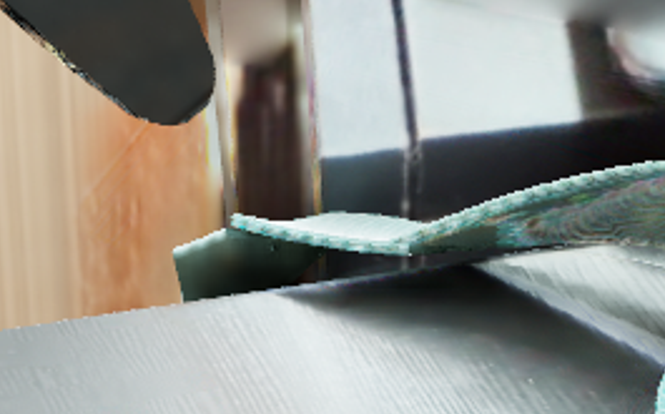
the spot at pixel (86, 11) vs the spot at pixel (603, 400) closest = The spot at pixel (86, 11)
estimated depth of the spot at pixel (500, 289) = 718 mm
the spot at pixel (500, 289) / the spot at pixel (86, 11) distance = 255 mm
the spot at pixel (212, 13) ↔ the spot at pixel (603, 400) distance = 115 mm
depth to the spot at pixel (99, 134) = 739 mm
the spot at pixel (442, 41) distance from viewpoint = 735 mm
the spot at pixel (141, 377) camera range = 686 mm
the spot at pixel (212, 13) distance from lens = 728 mm
